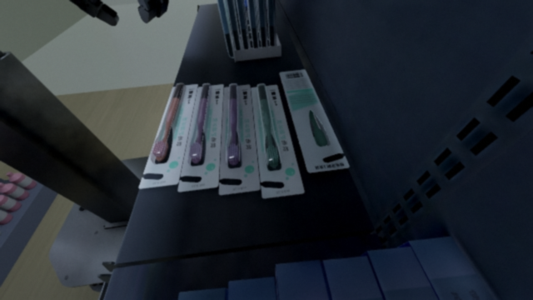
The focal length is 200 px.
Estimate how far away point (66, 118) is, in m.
0.56
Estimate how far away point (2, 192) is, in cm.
121.8
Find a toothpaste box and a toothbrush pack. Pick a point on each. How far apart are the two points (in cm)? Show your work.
Toothpaste box: at (441, 259), depth ≈ 12.8 cm
Toothbrush pack: at (275, 125), depth ≈ 32.5 cm
Offset in the image plane ≈ 14.4 cm
Depth offset = 32.5 - 12.8 = 19.7 cm
Distance = √(offset in the image plane² + depth offset²) = √(14.4² + 19.7²) = 24.4 cm
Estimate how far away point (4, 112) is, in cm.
42.4
